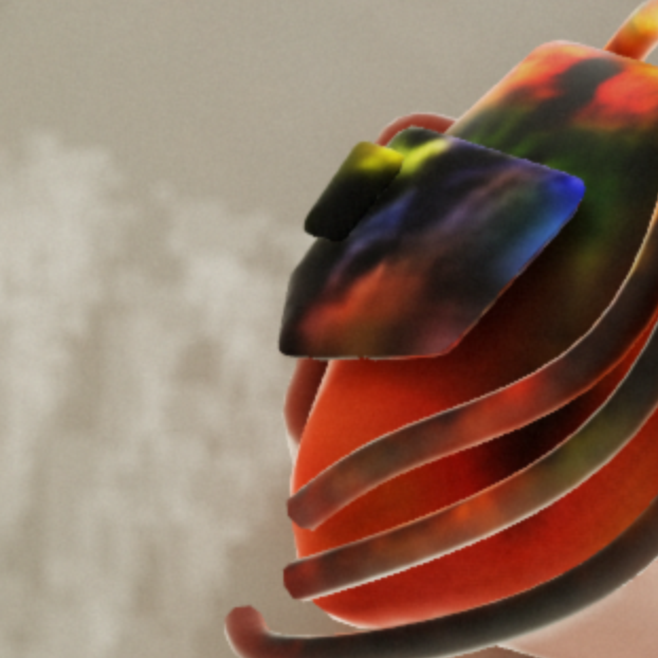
- Order the point at (13, 422) and the point at (563, 100) by distance to the camera: which is closest?
(a) the point at (563, 100)
(b) the point at (13, 422)
- a
- Order the point at (295, 197) and the point at (504, 398) by distance to the camera: which is closest?
(a) the point at (504, 398)
(b) the point at (295, 197)
- a
- Say how far the point at (563, 100) is from the point at (20, 432).
(a) 13.9 centimeters
(b) 75.9 centimeters
(c) 43.1 centimeters
(d) 24.5 centimeters
- a
